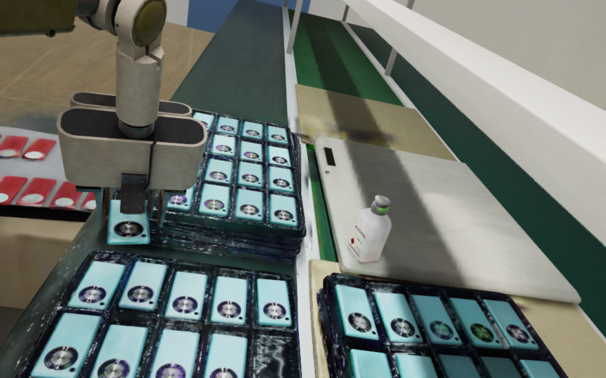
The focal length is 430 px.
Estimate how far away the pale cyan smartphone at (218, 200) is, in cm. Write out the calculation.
Real size ~ 5.5 cm
Opposite edges: (201, 198), (228, 202)
Size in the image = sqrt((228 - 201)**2 + (202 - 198)**2) = 27 px
Distance from the camera = focal length * real size / size in the image = 430 * 5.5 / 27 = 87.6 cm
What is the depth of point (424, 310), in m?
0.730
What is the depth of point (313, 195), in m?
1.141
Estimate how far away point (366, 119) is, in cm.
173.7
